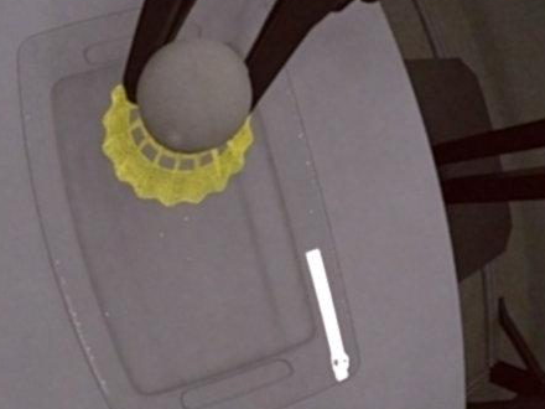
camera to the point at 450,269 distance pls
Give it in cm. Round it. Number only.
32

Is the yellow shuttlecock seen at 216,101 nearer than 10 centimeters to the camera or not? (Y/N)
Y

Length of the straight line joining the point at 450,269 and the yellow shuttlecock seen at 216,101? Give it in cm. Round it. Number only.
33

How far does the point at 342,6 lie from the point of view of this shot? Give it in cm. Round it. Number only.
12

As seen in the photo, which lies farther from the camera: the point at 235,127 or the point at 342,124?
point at 342,124

